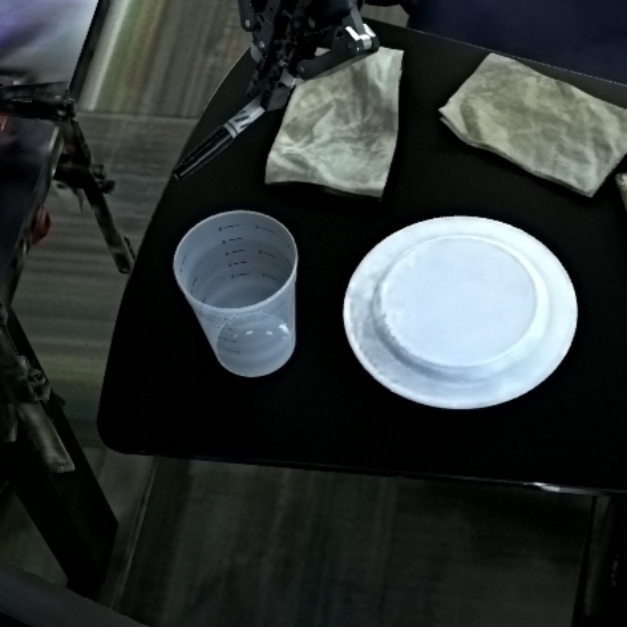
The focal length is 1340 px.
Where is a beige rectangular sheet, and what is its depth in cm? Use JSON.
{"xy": [334, 149], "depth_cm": 118.0}
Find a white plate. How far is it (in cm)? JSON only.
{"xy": [412, 300], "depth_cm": 108.9}
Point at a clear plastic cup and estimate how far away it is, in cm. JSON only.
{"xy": [247, 266], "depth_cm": 106.5}
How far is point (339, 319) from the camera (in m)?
1.100
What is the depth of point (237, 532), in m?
1.771
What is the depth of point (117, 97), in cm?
218.9
